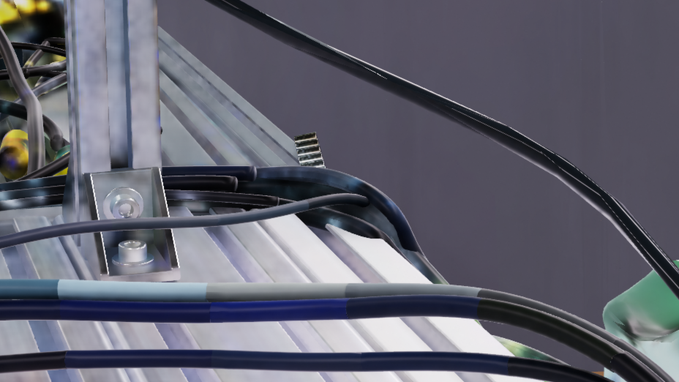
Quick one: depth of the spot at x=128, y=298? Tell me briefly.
The depth of the spot at x=128, y=298 is 528 mm.

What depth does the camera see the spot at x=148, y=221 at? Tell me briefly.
The distance between the lens and the spot at x=148, y=221 is 603 mm.

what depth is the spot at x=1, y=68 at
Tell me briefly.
The spot at x=1, y=68 lies at roughly 1163 mm from the camera.

